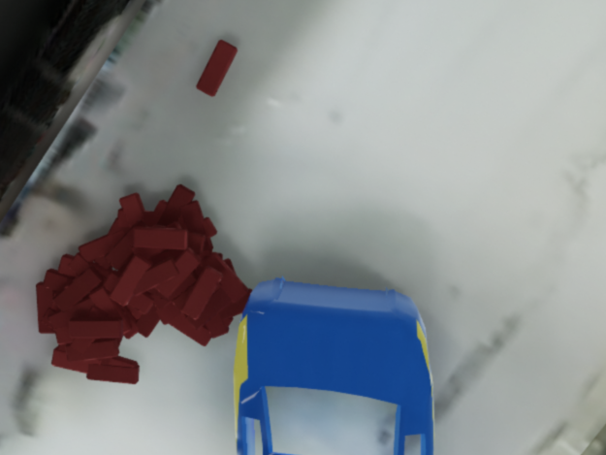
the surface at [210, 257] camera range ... 0.181 meters
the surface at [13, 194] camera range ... 0.181 meters
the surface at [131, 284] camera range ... 0.179 meters
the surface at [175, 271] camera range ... 0.178 meters
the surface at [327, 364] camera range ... 0.164 meters
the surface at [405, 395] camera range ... 0.165 meters
